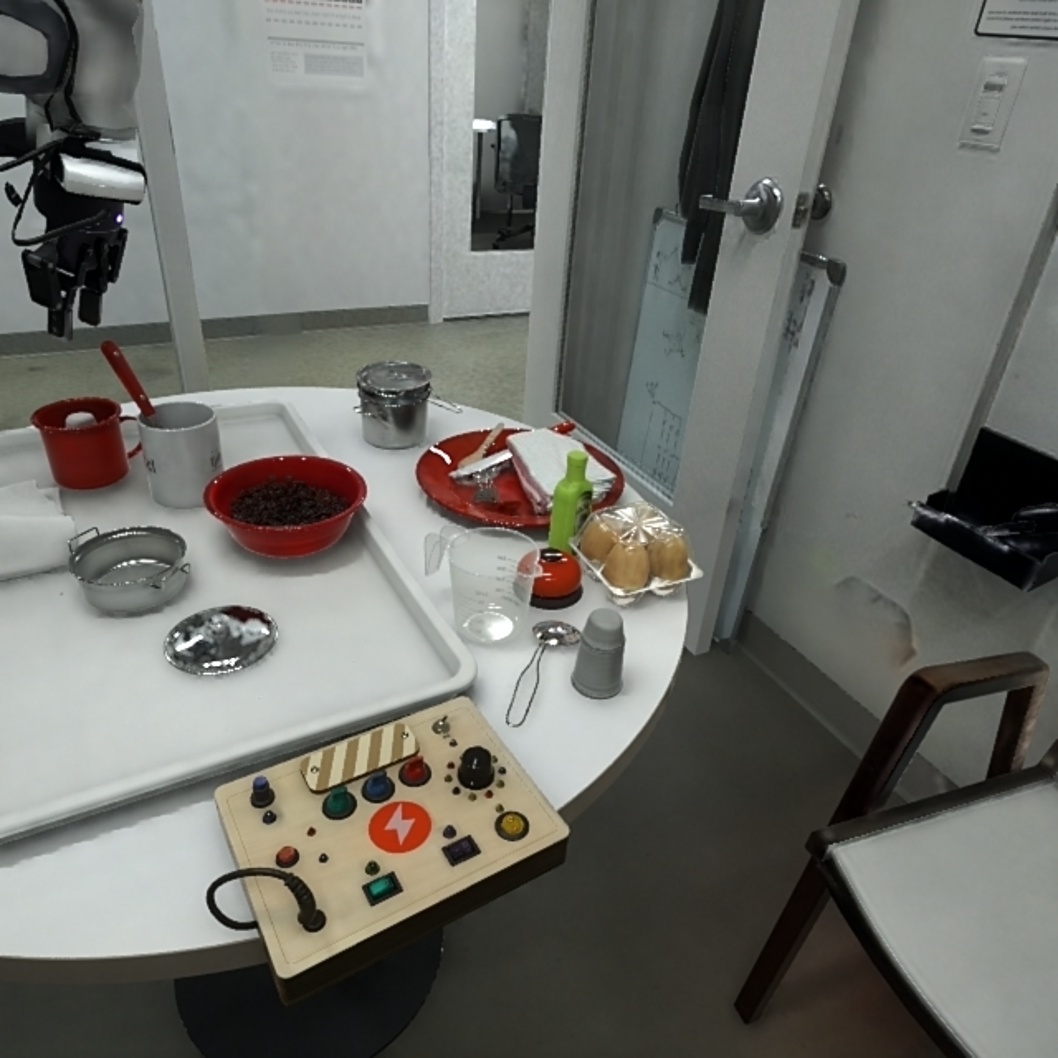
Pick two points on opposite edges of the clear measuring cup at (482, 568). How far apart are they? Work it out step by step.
True size ≈ 10.6 cm
Edges: (477, 641), (485, 527)
Size in the image = √((485 - 477)² + (641 - 527)²) = 114 px
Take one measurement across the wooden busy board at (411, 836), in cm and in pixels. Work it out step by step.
True size ≈ 19.5 cm
Edges: (246, 899), (538, 789)
Size in the image = √((538 - 246)² + (899 - 789)²) = 312 px
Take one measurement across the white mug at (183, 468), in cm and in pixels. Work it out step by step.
True size ≈ 12.5 cm
Edges: (174, 401), (190, 509)
Size in the image = √((190 - 174)² + (509 - 401)²) = 109 px
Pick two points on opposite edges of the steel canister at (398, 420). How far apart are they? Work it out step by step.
True size ≈ 8.7 cm
Edges: (362, 419), (428, 422)
Size in the image = √((428 - 362)² + (422 - 419)²) = 66 px
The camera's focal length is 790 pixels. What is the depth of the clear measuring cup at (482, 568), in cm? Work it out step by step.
Distance from the camera = focal length × true size / size in the image = 790 × 10.6 / 114 = 73.5 cm
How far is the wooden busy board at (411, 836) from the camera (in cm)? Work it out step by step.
Distance from the camera = focal length × true size / size in the image = 790 × 19.5 / 312 = 49.4 cm
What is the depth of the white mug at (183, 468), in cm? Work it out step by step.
Distance from the camera = focal length × true size / size in the image = 790 × 12.5 / 109 = 90.6 cm
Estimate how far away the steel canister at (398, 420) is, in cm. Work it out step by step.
Distance from the camera = focal length × true size / size in the image = 790 × 8.7 / 66 = 104.1 cm
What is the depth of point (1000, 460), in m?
1.23
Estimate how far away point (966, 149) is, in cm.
121.3
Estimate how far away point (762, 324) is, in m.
1.47
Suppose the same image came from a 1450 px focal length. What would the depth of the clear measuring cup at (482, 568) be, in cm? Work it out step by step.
Distance from the camera = focal length × true size / size in the image = 1450 × 10.6 / 114 = 134.8 cm
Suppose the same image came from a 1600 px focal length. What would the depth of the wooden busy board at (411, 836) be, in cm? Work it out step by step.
Distance from the camera = focal length × true size / size in the image = 1600 × 19.5 / 312 = 100.0 cm
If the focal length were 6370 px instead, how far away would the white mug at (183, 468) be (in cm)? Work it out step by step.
Distance from the camera = focal length × true size / size in the image = 6370 × 12.5 / 109 = 730.5 cm
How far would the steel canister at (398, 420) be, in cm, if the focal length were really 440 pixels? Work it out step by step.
Distance from the camera = focal length × true size / size in the image = 440 × 8.7 / 66 = 58.0 cm
